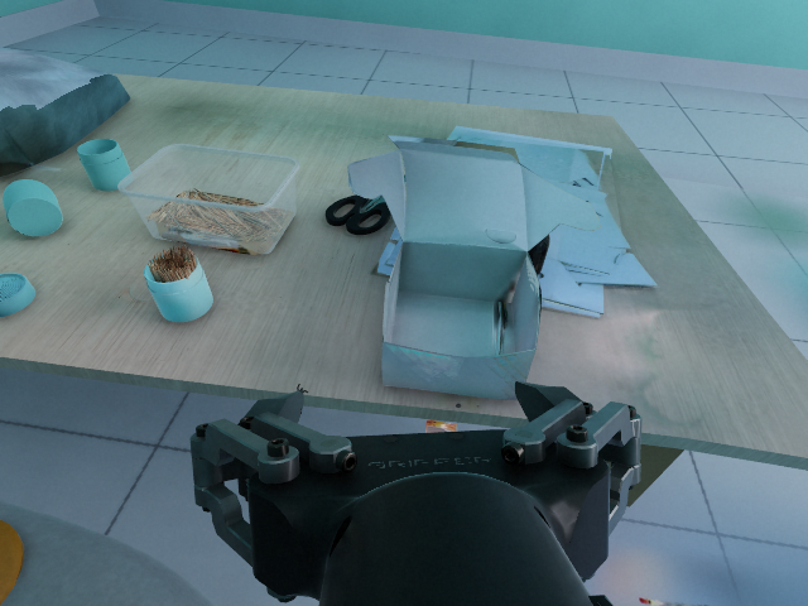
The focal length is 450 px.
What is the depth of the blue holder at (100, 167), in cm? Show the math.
Actual size ≈ 5.2 cm
Edges: (87, 172), (123, 153)
Size in the image = √((123 − 87)² + (172 − 153)²) = 41 px
Depth = focal length × actual size ÷ size in the image = 450 × 5.2 ÷ 41 = 57.1 cm
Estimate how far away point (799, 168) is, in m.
1.394
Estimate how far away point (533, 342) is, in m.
0.374
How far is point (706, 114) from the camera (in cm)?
168.4
